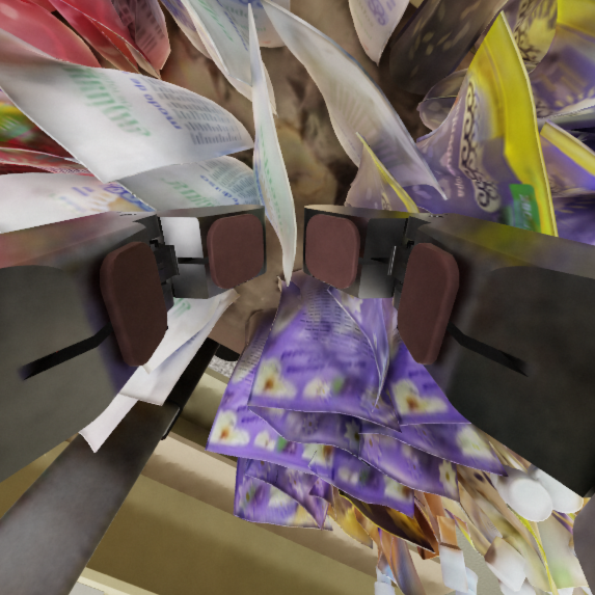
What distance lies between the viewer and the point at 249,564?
1.311 metres

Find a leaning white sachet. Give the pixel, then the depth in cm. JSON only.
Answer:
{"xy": [355, 87], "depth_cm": 12.1}

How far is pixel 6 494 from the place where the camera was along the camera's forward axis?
1029 millimetres

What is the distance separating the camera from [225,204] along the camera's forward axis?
0.594 ft

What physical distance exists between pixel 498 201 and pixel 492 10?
5.63 inches

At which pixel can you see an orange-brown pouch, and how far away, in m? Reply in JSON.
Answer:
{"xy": [444, 528], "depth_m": 0.218}

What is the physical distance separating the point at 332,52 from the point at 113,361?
0.446 feet

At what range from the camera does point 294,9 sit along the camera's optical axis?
0.215 metres

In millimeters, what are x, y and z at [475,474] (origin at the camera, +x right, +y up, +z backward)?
(166, -165, -253)

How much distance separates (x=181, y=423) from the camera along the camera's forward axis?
1628mm

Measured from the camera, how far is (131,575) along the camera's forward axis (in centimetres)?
106.8

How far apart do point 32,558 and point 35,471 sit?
4.121 feet

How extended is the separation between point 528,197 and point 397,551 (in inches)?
12.21

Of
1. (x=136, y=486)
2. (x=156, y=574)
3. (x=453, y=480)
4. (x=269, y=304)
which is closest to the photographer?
(x=453, y=480)

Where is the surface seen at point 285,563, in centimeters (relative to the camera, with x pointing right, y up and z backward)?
(-7.4, -138.6, -139.7)

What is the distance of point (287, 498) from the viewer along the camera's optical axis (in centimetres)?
24.1

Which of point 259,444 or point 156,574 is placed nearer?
point 259,444

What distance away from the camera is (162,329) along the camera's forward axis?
7.4cm

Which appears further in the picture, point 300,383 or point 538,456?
point 300,383
